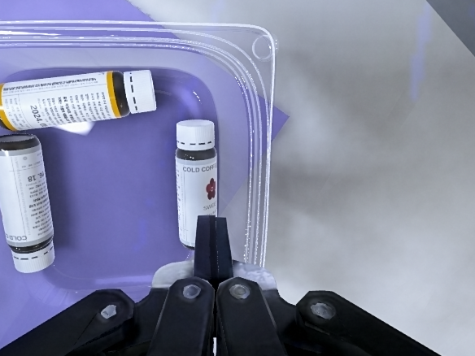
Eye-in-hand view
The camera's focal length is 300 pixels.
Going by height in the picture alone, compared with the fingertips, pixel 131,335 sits lower.
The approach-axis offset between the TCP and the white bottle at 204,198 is 5.4 cm.
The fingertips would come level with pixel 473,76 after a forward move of 11.1 cm.
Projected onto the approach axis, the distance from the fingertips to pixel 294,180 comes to 9.2 cm.
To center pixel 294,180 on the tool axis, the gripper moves 5.9 cm right and 1.2 cm down.
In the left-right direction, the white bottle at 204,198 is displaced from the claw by 0.3 cm left.
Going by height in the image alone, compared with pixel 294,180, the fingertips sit lower.
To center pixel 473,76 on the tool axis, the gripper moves 18.0 cm right and 5.6 cm up.
